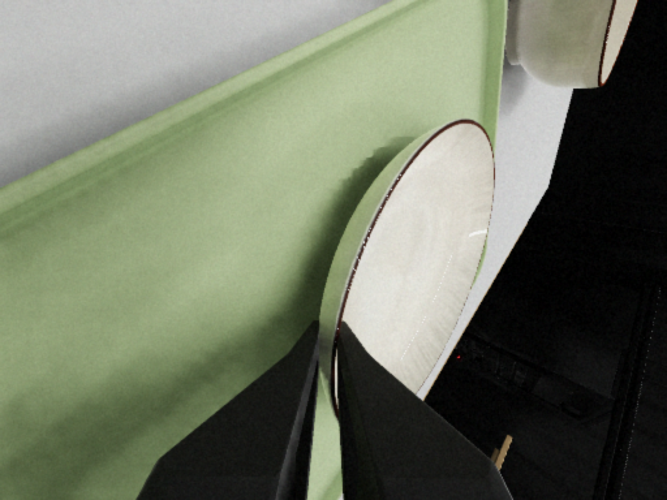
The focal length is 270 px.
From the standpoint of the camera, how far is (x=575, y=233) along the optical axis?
142.8 centimetres

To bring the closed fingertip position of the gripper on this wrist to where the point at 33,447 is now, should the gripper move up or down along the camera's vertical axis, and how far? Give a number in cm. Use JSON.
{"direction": "down", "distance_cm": 1.7}

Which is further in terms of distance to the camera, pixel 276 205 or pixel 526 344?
pixel 526 344

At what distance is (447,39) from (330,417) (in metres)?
0.242

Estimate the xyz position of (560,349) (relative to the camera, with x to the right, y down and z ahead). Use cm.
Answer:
(113.7, 49.9, 133.4)

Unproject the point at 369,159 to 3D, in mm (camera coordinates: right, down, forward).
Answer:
(18, -44, 131)

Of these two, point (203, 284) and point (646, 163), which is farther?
point (646, 163)

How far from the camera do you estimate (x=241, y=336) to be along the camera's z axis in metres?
0.108

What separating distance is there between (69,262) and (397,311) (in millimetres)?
160

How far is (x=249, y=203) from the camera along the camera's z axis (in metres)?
0.093

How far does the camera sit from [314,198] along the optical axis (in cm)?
11.3

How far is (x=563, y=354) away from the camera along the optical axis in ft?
4.314

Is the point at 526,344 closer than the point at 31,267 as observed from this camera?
No

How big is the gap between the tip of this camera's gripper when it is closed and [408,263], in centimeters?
7.7

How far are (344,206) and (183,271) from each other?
0.074m

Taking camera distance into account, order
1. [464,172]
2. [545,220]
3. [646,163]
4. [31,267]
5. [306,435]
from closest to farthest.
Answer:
[31,267] → [306,435] → [464,172] → [646,163] → [545,220]

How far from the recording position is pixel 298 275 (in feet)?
0.395

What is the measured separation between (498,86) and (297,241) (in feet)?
0.622

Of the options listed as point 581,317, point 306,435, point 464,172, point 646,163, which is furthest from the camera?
point 581,317

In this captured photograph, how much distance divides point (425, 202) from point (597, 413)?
1824 mm

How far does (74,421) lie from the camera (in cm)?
7.5

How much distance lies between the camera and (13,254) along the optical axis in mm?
58

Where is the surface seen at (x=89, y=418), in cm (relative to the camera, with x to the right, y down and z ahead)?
(-7.1, 4.9, 7.8)

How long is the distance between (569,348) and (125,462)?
5.920 feet

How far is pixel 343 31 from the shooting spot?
0.086 m

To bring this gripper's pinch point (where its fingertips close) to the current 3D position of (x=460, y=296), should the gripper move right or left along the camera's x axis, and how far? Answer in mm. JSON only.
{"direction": "right", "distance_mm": 109}

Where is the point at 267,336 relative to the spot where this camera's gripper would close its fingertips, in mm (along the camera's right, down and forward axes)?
(-27, 3, 3)
